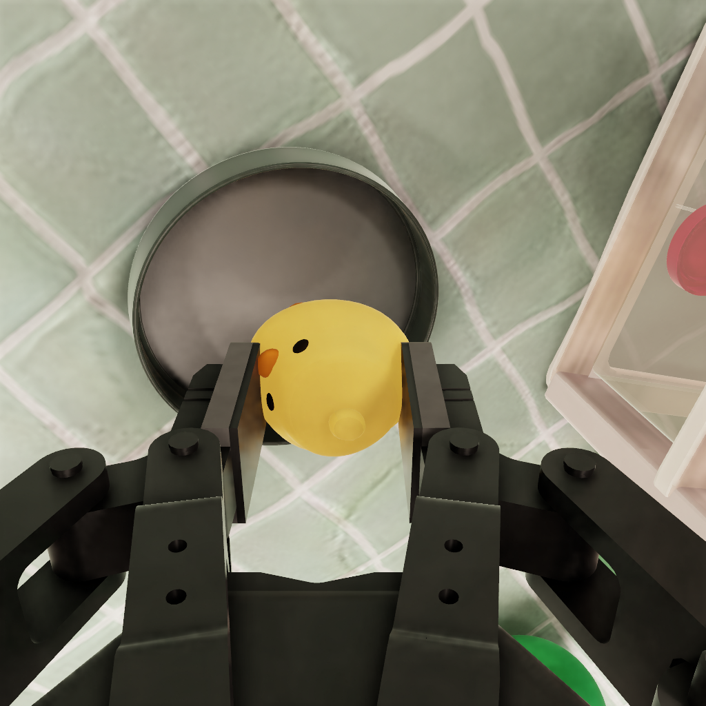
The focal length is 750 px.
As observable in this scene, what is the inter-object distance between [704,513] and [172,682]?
0.501 ft

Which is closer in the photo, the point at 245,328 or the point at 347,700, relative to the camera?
the point at 347,700

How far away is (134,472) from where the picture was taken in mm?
129

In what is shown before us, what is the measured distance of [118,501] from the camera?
122 mm

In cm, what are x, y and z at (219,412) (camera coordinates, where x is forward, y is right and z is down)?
(13.9, -2.5, 1.1)

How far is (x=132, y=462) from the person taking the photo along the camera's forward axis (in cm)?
13.1

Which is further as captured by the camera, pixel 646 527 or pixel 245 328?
pixel 245 328

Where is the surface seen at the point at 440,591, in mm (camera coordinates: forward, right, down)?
(92, 11, 29)

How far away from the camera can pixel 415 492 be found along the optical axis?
5.54 inches

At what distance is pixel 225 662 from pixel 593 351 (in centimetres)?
19.3

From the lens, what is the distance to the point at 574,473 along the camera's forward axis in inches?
4.71

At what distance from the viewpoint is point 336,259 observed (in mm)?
206

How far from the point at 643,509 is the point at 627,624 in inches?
0.67

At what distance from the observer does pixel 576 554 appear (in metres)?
0.123

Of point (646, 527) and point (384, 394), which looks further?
point (384, 394)

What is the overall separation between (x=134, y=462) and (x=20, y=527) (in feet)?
0.082

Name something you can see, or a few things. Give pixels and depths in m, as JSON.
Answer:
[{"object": "yellow round toy", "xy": [343, 409], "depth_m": 0.152}]

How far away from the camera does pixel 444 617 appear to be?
88mm
